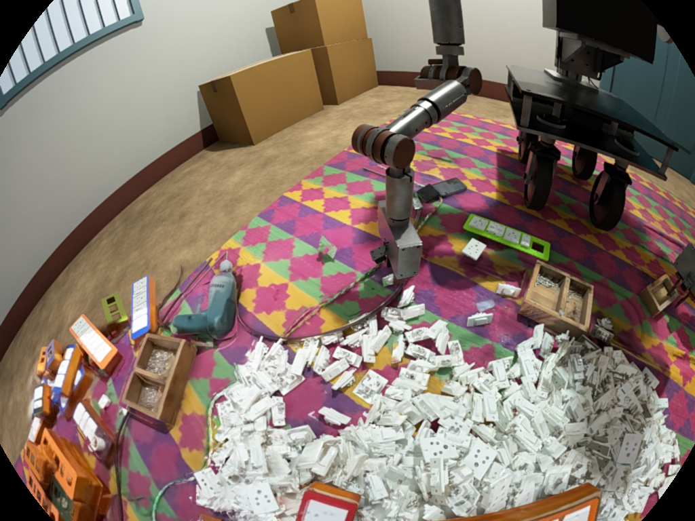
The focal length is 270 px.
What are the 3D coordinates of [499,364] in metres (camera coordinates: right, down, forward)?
(0.281, 0.192, 0.419)

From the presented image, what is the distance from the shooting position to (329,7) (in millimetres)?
1228

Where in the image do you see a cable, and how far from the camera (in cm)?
[381, 305], 54.9 cm

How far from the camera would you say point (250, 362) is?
508mm

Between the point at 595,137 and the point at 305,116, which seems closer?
the point at 595,137

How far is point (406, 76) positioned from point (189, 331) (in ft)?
7.345

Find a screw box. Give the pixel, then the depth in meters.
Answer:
(164, 393), 0.443 meters

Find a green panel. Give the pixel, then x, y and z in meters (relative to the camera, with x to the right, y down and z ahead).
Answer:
[518, 243], at (0.439, -0.043, 0.598)

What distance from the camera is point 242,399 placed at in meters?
0.444

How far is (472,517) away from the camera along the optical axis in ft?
0.680

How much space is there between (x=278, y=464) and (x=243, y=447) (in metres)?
0.070

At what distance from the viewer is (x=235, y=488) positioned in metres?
0.311

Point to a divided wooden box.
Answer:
[560,287]

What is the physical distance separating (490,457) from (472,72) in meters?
0.712

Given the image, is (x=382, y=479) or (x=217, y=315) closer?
(x=382, y=479)

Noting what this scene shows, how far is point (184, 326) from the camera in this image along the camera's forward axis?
1.842 feet

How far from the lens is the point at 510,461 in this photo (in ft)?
0.913

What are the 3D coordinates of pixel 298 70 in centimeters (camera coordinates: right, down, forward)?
(-30.0, -117.6, 136.9)

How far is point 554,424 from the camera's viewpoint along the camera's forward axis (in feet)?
0.980

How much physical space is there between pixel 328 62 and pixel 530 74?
1340 millimetres

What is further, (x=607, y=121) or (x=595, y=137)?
(x=607, y=121)

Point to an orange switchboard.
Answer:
[93,338]
